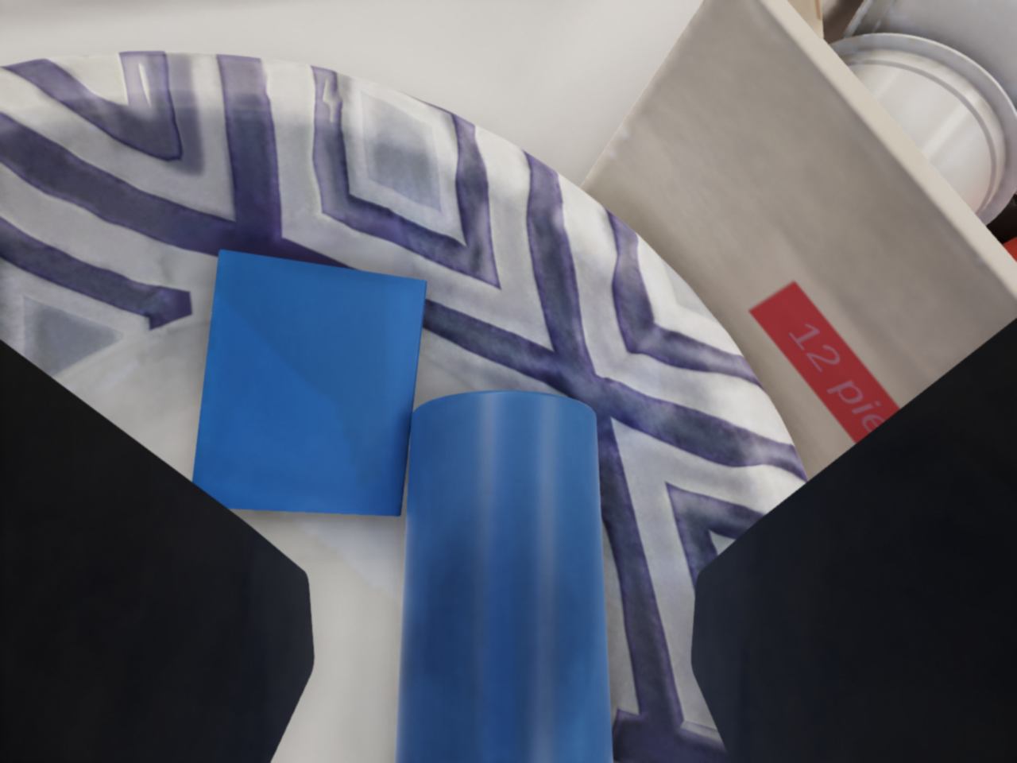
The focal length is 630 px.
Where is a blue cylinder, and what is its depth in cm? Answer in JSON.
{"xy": [522, 648], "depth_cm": 7.7}
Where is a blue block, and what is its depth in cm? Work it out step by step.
Pixel: (297, 342)
Opposite edges: (294, 511), (323, 264)
Size in pixels = sqrt((323 - 294)^2 + (511 - 264)^2) = 249 px
Physical size: about 3.7 cm
Depth = focal length * physical size / size in pixels = 630 * 3.7 / 249 = 9.4 cm
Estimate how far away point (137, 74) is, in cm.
8.0
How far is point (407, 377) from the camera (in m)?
0.10
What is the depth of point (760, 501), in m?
0.09
